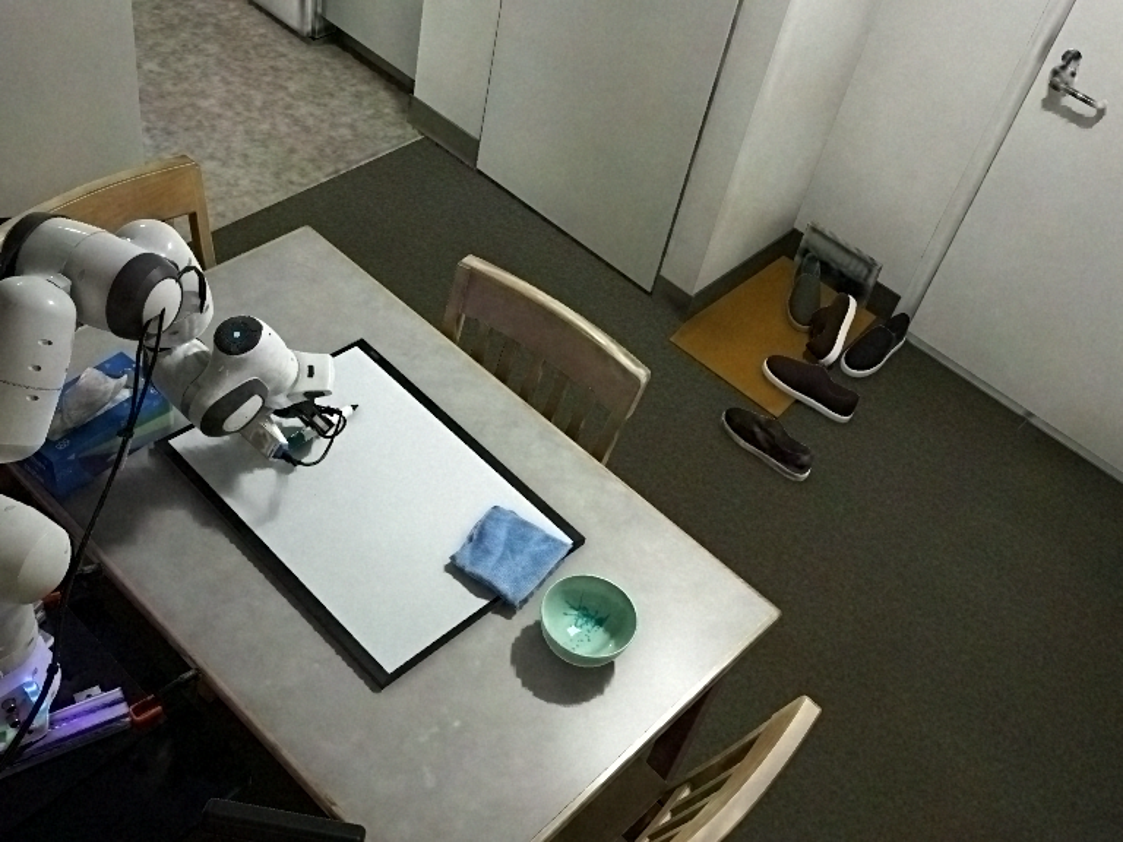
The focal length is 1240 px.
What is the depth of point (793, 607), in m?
2.993
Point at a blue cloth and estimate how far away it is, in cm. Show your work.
Position in the image: (512, 566)
Edge pixels: (475, 524), (543, 578)
Span in pixels = sqrt((543 - 475)^2 + (578 - 524)^2) = 87 px
Actual span ≈ 14.4 cm
Depth = focal length * actual span / span in pixels = 1240 * 14.4 / 87 = 205.2 cm
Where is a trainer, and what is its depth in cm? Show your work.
Position in the image: (778, 446)
Edge pixels: (725, 412), (809, 466)
Span in pixels = sqrt((809 - 725)^2 + (466 - 412)^2) = 100 px
Actual span ≈ 27.2 cm
Depth = focal length * actual span / span in pixels = 1240 * 27.2 / 100 = 337.3 cm
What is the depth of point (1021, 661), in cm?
300.2
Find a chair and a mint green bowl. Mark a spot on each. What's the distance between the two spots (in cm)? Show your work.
Chair: at (610, 363), depth ≈ 219.1 cm
Mint green bowl: at (590, 638), depth ≈ 191.2 cm
Difference across the image ≈ 44.0 cm
Depth difference = 219.1 - 191.2 = 27.9 cm
Distance = sqrt(difference across the image^2 + depth difference^2) = sqrt(44.0^2 + 27.9^2) = 52.1 cm
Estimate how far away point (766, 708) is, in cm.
278.5
